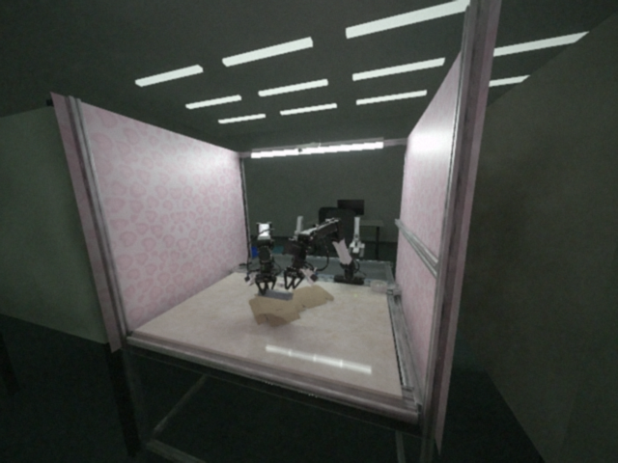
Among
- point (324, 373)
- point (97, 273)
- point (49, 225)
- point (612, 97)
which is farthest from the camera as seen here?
point (49, 225)

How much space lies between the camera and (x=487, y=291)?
0.759 metres

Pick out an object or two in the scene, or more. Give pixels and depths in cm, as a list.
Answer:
- flattened brown cardboard box (268, 305): 106.2 cm

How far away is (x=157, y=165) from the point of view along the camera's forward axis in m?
1.044

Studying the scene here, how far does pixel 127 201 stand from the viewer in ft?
2.999

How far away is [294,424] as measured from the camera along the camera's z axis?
1.196 m

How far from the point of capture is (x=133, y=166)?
934 millimetres

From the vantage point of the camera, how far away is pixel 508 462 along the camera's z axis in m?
1.015

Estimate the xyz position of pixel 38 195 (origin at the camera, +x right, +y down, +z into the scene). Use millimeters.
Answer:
(-1154, -154, 858)

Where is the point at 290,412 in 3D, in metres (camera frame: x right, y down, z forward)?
(-0.118, 1.137, 1.265)

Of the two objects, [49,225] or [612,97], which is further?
[49,225]

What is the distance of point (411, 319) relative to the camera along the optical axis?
931mm

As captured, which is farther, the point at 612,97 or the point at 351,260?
the point at 351,260

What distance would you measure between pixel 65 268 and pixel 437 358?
1478 mm

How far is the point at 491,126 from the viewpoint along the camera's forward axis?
0.769 m

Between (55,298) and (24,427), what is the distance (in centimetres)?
100.5

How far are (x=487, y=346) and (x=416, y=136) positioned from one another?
3.182ft

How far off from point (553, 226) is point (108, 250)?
1.468m
